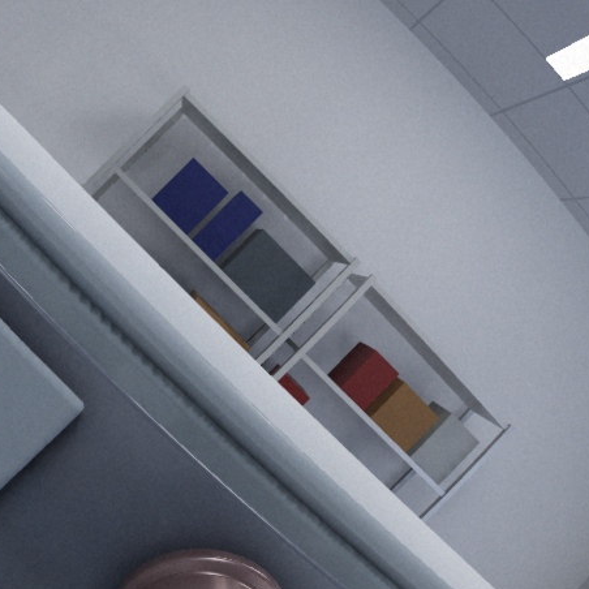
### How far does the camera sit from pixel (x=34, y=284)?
5.9 in.

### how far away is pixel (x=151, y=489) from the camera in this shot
6.1 in.

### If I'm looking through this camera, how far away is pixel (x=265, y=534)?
6.4 in.

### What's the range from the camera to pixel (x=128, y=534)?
6.1 in.

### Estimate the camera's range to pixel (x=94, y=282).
5.9 in.

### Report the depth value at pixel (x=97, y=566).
6.1 in.

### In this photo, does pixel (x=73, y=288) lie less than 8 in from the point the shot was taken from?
Yes.

